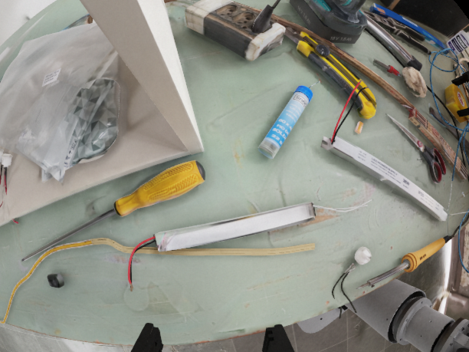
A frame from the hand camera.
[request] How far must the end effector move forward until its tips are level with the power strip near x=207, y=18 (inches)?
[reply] 6.9in
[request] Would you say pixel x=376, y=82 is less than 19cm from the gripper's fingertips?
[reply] no
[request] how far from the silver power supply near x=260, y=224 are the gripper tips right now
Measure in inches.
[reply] 5.9in
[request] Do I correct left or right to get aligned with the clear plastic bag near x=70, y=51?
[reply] left
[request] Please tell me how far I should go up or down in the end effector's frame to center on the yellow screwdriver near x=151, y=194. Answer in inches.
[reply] up by 1.6in
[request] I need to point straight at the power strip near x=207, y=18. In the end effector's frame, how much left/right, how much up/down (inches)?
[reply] left by 0.5in, up by 10.5in
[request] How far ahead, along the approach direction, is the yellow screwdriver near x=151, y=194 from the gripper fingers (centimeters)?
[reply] 14.3cm
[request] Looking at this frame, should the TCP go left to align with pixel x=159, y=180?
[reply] yes
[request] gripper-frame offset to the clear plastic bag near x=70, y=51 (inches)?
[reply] left by 8.5in, up by 9.8in, forward by 6.6in
